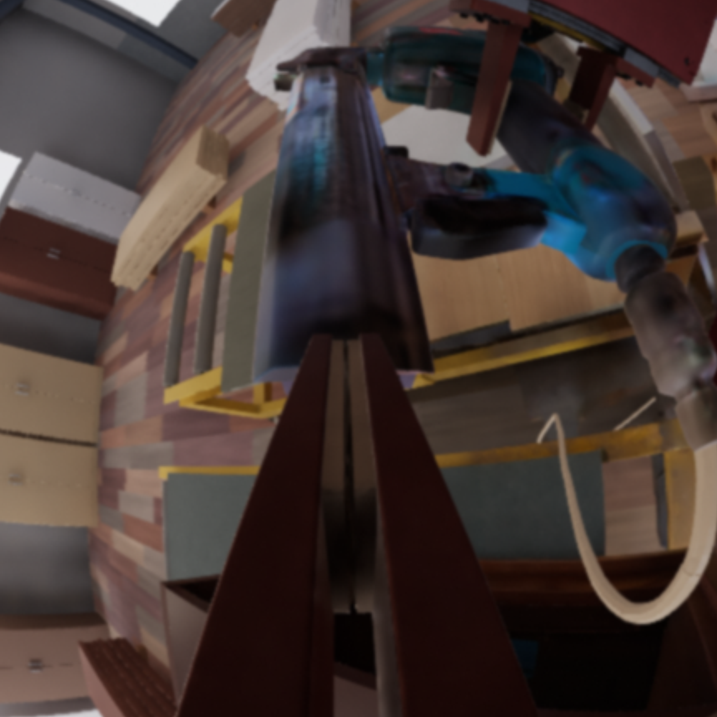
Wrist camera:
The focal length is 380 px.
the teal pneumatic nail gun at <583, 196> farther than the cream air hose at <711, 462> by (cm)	3.1
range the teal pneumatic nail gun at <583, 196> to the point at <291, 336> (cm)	9.8
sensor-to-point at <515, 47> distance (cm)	11.2
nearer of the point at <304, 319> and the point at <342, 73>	point at <304, 319>
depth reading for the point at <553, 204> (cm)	10.2
